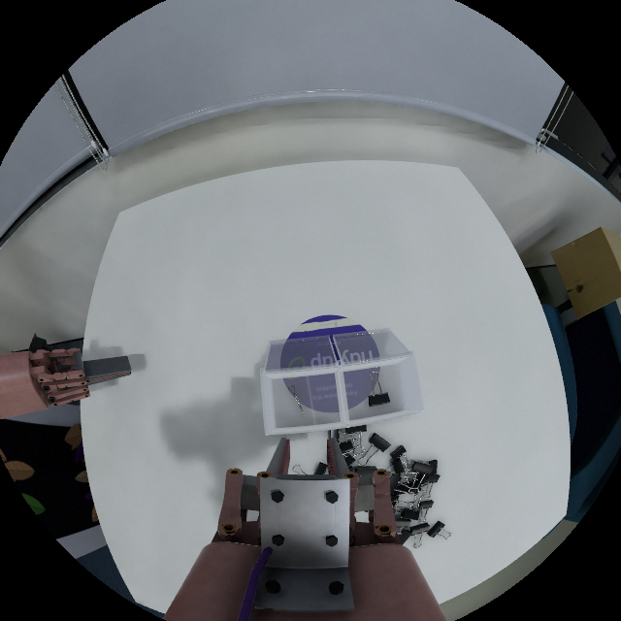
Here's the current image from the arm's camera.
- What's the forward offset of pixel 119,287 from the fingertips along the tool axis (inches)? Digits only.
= 6.1
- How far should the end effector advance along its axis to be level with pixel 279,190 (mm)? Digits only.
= 212
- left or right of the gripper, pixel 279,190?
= left
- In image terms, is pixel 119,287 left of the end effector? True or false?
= True.
